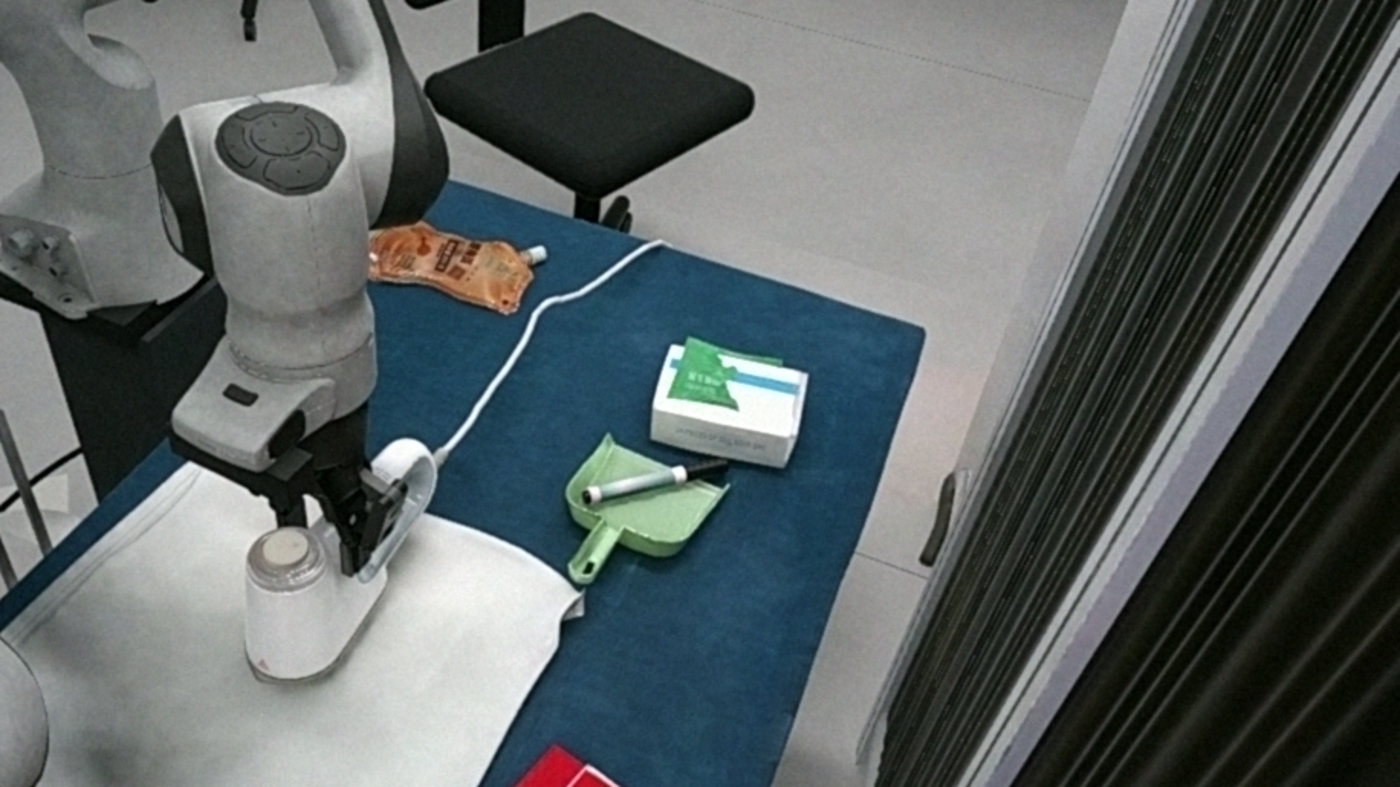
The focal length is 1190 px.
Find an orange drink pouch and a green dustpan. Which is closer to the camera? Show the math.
Orange drink pouch: at (395, 260), depth ~ 127.1 cm
Green dustpan: at (628, 517), depth ~ 104.1 cm
Comparison: 104.1 < 127.1
Closer to the camera: green dustpan
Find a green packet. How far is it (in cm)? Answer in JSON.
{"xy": [703, 387], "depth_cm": 111.4}
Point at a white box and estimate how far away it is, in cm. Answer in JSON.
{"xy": [768, 442], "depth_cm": 108.6}
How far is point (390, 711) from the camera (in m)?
0.873
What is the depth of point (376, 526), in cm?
79.9
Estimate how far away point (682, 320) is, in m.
1.255
